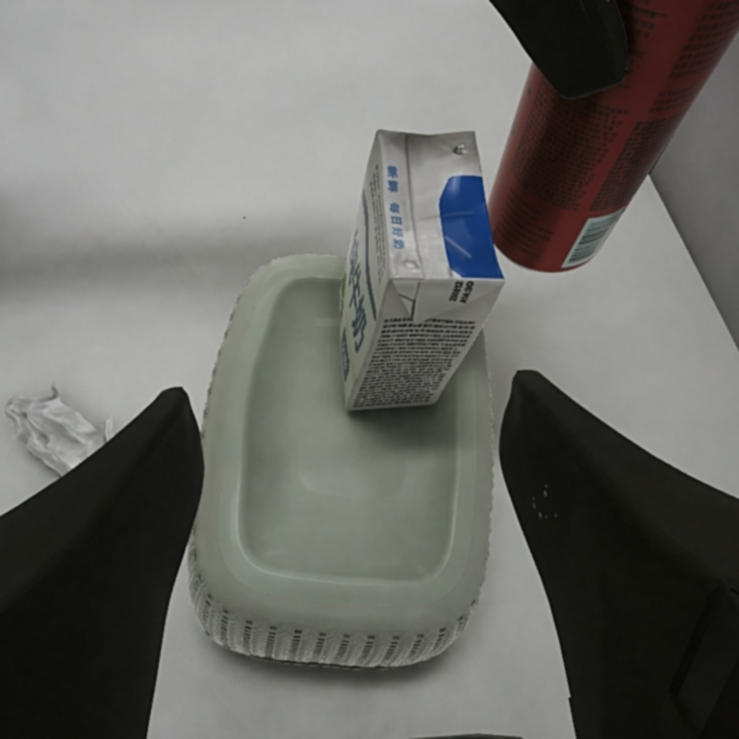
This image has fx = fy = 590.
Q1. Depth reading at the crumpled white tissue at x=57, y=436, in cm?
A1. 34.6 cm

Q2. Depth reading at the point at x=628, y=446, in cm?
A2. 8.8 cm

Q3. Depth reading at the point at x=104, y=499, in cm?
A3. 7.9 cm

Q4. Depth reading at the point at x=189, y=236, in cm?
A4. 44.1 cm

